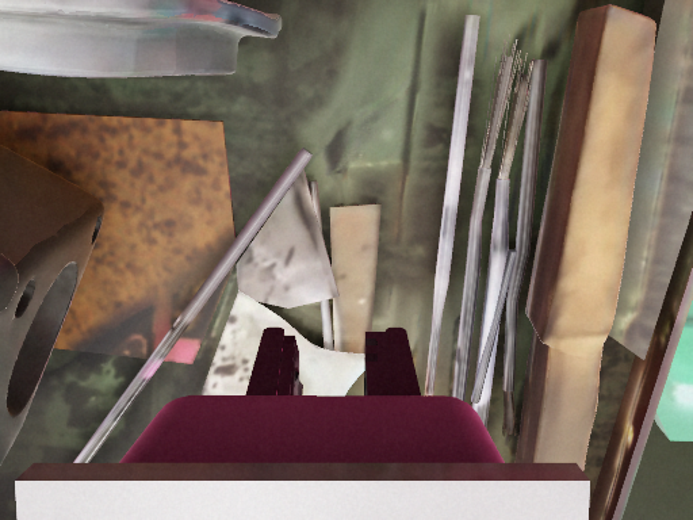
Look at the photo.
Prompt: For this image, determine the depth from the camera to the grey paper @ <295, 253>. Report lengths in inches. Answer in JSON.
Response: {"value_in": 9.9}

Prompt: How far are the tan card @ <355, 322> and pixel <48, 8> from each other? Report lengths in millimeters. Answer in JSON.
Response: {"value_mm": 161}

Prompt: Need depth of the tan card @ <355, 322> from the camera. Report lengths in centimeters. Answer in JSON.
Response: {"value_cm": 26.0}

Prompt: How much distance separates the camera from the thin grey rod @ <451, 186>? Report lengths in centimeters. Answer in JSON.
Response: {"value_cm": 24.2}

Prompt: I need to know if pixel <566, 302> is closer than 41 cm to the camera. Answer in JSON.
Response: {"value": true}

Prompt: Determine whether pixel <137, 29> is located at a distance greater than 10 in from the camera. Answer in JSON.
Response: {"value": false}

